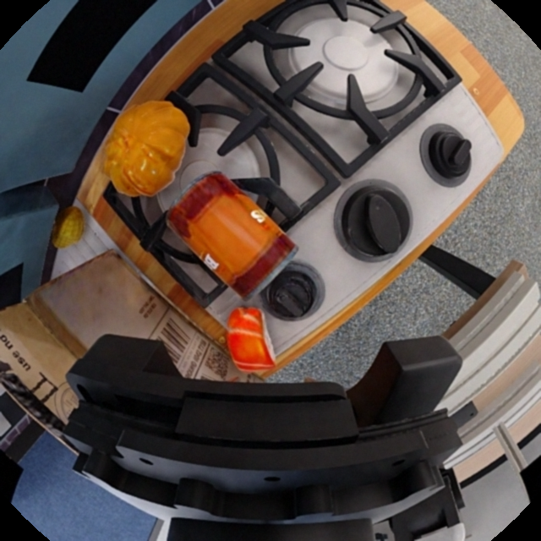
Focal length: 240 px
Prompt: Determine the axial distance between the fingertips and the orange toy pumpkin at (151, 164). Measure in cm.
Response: 1.8 centimetres

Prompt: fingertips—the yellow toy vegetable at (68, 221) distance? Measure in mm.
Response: 231 millimetres

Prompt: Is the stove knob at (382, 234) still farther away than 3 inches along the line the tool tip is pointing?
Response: no

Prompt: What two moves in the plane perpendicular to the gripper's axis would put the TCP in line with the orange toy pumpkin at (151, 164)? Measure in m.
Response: 0.067 metres to the left / 0.138 metres up

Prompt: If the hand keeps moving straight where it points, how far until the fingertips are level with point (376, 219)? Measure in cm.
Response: 3.0 centimetres

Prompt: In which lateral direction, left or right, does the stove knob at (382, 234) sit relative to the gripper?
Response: right

